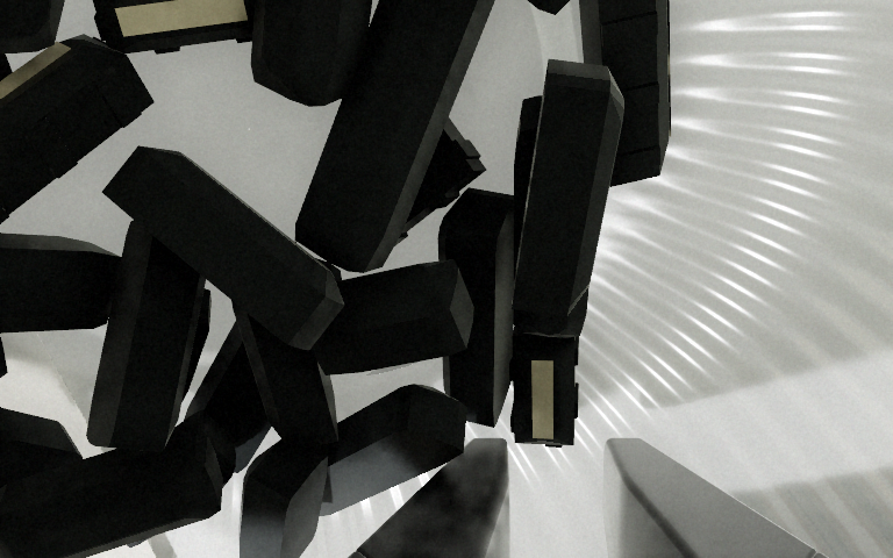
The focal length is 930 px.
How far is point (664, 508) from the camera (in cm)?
8.5
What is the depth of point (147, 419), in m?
0.086
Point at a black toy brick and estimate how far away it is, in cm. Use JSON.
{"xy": [400, 93], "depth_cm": 7.7}
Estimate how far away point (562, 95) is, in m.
0.074
